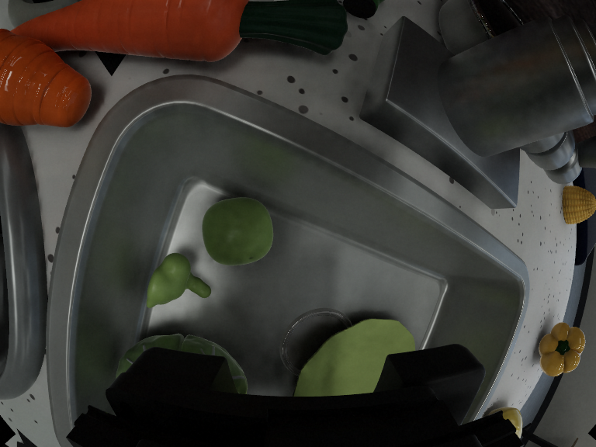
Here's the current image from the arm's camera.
the green round fruit at x=229, y=238 camera distance	0.108 metres
the green round fruit at x=229, y=238 → the surface at x=225, y=213 length	0.012 metres
the surface at x=489, y=344 z-depth	0.133 metres
depth of the surface at x=136, y=178	0.080 metres
the green vegetable at x=172, y=272 range from camera	0.112 metres
camera-to-yellow bell pepper at x=553, y=360 distance	0.117 metres
